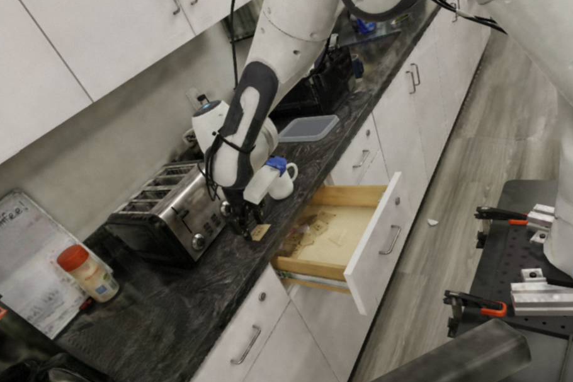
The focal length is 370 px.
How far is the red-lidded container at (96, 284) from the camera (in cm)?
100.1
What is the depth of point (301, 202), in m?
1.064
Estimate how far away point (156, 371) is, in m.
0.778
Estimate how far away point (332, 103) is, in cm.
140.1
